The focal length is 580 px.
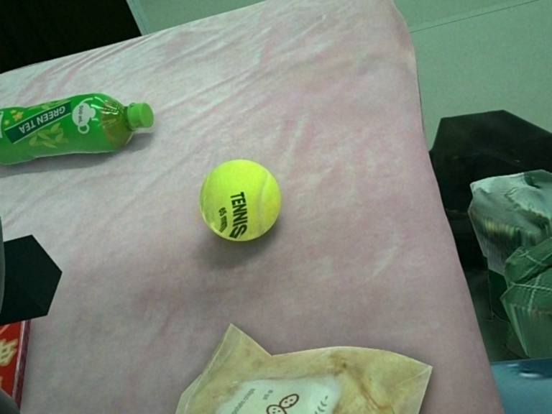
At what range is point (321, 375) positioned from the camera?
0.32m

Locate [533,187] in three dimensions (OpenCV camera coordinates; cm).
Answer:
(42.8, -3.3, 96.1)

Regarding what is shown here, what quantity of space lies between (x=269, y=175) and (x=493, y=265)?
2.762 feet

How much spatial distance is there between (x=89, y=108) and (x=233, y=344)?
373 millimetres

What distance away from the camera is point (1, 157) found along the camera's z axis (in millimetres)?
697

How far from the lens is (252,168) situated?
0.46 meters

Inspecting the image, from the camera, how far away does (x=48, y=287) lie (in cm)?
25.2

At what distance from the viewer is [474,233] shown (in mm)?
1208

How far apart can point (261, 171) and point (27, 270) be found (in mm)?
248

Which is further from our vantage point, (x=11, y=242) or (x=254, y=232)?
(x=254, y=232)

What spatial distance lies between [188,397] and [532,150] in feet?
3.41

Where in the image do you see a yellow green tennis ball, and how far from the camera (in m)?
[226, 209], 0.449 m

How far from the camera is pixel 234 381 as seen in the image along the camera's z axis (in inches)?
13.93

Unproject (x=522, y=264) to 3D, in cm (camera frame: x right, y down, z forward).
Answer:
(40.9, 9.5, 95.9)

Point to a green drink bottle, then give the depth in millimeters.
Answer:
(24, 140), 674 millimeters

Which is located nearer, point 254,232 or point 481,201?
point 254,232

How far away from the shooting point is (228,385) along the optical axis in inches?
13.82

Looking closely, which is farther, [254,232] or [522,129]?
[522,129]

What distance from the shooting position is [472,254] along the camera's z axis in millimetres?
1168
